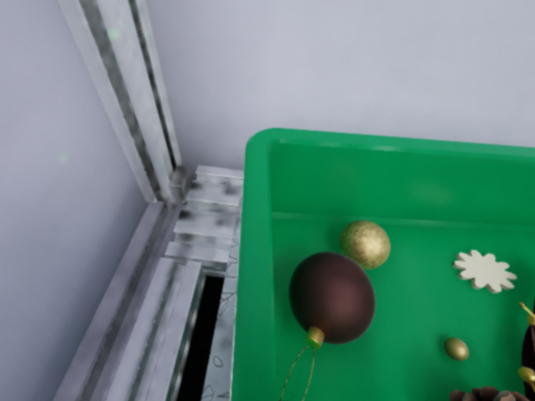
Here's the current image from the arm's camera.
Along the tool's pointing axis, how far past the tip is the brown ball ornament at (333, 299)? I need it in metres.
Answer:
The brown ball ornament at (333, 299) is 0.023 metres ahead.
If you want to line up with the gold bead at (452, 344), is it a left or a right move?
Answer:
Confirmed: right.
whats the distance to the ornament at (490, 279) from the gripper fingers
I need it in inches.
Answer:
Close to 6.0 inches.
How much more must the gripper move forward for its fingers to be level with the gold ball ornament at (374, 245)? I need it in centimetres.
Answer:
5.7 centimetres along the approach axis.
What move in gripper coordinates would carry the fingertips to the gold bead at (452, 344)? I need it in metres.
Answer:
The fingertips will meet the gold bead at (452, 344) after a gripper-frame move of 0.091 metres to the right, 0.018 metres down and 0.035 metres forward.
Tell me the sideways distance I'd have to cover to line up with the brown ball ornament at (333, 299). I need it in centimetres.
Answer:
2.8 centimetres to the right, roughly.
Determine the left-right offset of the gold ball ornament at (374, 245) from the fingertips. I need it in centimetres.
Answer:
Estimate: 5.9 centimetres to the right.
